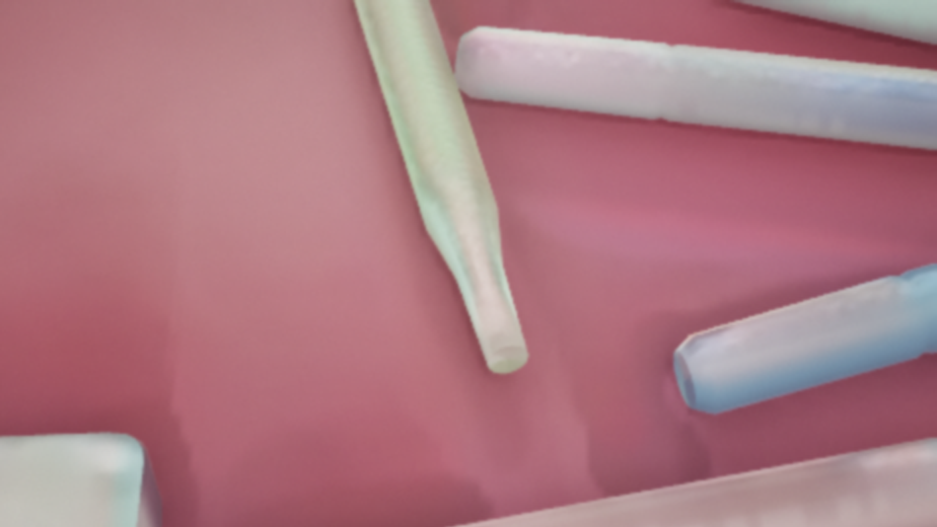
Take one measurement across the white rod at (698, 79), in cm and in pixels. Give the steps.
Actual size ~ 1.2 cm
Edge pixels: (693, 123), (702, 46)
Size in the image = sqrt((702 - 693)**2 + (123 - 46)**2) = 78 px
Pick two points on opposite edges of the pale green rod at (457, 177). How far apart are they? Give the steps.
Actual size ~ 1.1 cm
Edge pixels: (414, 192), (484, 169)
Size in the image = sqrt((484 - 414)**2 + (192 - 169)**2) = 74 px
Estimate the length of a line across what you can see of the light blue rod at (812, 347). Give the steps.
Actual size ~ 1.1 cm
Edge pixels: (800, 302), (823, 383)
Size in the image = sqrt((823 - 800)**2 + (383 - 302)**2) = 84 px
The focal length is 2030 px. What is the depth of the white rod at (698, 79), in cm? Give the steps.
Depth = focal length * actual size / size in the image = 2030 * 1.2 / 78 = 31.2 cm
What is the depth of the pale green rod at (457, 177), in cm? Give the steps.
Depth = focal length * actual size / size in the image = 2030 * 1.1 / 74 = 30.2 cm
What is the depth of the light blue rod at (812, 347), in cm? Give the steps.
Depth = focal length * actual size / size in the image = 2030 * 1.1 / 84 = 26.6 cm
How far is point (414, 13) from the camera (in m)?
0.32
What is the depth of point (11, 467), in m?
0.26
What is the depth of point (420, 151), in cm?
29.9
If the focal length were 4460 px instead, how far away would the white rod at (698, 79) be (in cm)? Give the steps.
Depth = focal length * actual size / size in the image = 4460 * 1.2 / 78 = 68.6 cm
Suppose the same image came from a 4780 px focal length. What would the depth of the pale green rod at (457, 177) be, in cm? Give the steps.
Depth = focal length * actual size / size in the image = 4780 * 1.1 / 74 = 71.1 cm
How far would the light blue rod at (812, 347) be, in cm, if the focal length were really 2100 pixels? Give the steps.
Depth = focal length * actual size / size in the image = 2100 * 1.1 / 84 = 27.5 cm
